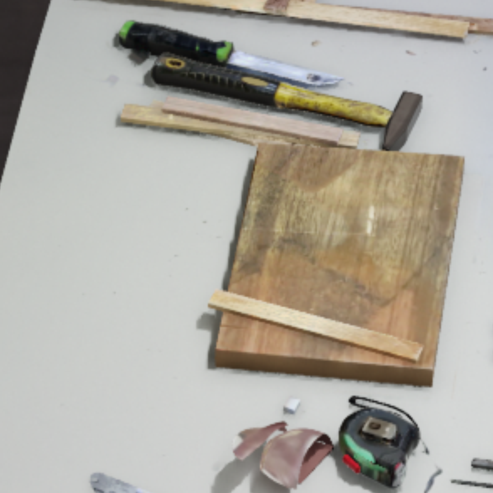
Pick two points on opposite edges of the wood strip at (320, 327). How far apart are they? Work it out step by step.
Actual span ≈ 19.9 cm
Edge pixels: (211, 298), (420, 354)
Span in pixels = sqrt((420 - 211)^2 + (354 - 298)^2) = 216 px
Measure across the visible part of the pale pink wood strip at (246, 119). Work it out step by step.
Actual span ≈ 17.6 cm
Edge pixels: (164, 104), (340, 137)
Span in pixels = sqrt((340 - 164)^2 + (137 - 104)^2) = 179 px
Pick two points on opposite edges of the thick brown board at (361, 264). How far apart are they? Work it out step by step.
Actual span ≈ 19.7 cm
Edge pixels: (236, 246), (447, 277)
Span in pixels = sqrt((447 - 236)^2 + (277 - 246)^2) = 213 px
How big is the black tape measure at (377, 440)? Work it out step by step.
Actual span ≈ 6.6 cm
Edge pixels: (340, 426), (410, 454)
Span in pixels = sqrt((410 - 340)^2 + (454 - 426)^2) = 75 px
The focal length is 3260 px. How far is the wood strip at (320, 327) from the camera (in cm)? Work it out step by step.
Distance = focal length * actual span / span in pixels = 3260 * 19.9 / 216 = 300.3 cm
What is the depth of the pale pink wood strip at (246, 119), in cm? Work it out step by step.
Distance = focal length * actual span / span in pixels = 3260 * 17.6 / 179 = 320.5 cm
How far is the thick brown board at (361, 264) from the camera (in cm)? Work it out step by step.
Distance = focal length * actual span / span in pixels = 3260 * 19.7 / 213 = 301.5 cm
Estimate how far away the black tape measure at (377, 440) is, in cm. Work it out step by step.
Distance = focal length * actual span / span in pixels = 3260 * 6.6 / 75 = 286.9 cm
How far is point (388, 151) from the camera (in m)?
3.08
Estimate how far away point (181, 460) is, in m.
2.86
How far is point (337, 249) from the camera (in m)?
3.00
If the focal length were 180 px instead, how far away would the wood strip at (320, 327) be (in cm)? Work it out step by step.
Distance = focal length * actual span / span in pixels = 180 * 19.9 / 216 = 16.6 cm
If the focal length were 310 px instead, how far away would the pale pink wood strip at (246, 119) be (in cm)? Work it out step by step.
Distance = focal length * actual span / span in pixels = 310 * 17.6 / 179 = 30.5 cm
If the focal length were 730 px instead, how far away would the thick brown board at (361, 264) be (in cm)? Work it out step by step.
Distance = focal length * actual span / span in pixels = 730 * 19.7 / 213 = 67.5 cm
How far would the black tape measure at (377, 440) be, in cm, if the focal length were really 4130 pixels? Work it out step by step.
Distance = focal length * actual span / span in pixels = 4130 * 6.6 / 75 = 363.4 cm
